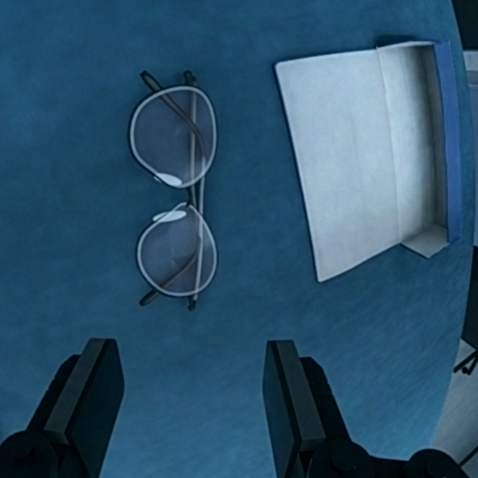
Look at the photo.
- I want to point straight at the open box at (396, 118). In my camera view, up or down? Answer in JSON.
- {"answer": "up"}
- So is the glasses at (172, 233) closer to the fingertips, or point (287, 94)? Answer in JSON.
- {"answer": "glasses at (172, 233)"}
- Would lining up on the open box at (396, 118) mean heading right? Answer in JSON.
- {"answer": true}
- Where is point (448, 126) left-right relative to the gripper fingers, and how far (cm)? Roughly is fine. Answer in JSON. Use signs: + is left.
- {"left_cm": -17}
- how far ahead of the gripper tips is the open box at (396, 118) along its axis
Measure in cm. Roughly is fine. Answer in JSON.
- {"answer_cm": 16}
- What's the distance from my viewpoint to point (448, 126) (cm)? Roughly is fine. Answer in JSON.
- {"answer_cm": 19}
